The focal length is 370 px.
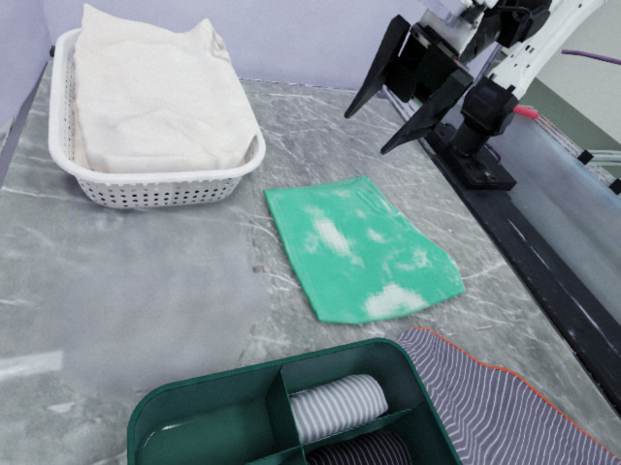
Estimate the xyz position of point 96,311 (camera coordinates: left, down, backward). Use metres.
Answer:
(0.218, 0.081, -0.375)

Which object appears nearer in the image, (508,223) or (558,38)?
(558,38)

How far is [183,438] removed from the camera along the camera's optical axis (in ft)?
1.054

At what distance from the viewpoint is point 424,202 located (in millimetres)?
661

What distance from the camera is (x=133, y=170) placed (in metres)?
0.427

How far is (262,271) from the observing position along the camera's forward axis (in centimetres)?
46.4

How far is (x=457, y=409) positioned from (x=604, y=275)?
18.40 inches

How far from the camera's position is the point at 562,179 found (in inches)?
34.78

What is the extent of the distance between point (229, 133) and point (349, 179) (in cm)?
23.1

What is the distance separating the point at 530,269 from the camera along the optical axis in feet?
2.017

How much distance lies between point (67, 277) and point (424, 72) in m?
0.458

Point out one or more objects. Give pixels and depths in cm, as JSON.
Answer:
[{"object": "white plastic basket", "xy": [59, 67], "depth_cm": 48.2}]

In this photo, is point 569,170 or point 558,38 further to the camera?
point 569,170

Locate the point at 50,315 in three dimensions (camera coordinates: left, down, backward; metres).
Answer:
(0.254, 0.081, -0.360)

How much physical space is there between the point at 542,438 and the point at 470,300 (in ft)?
0.592

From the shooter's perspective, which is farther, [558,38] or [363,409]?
[558,38]

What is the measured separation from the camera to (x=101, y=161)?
413mm

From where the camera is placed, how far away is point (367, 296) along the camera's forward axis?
1.554ft
